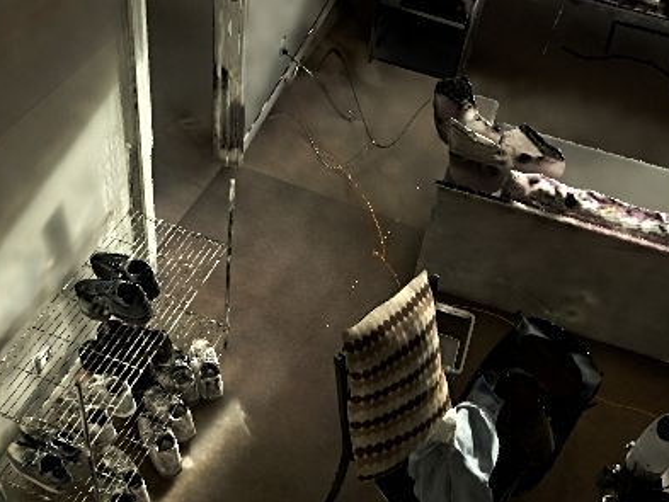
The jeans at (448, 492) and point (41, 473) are 1.30 meters apart.
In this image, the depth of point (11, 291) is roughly 2.59 meters.
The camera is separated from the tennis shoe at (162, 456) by 2.89 meters.
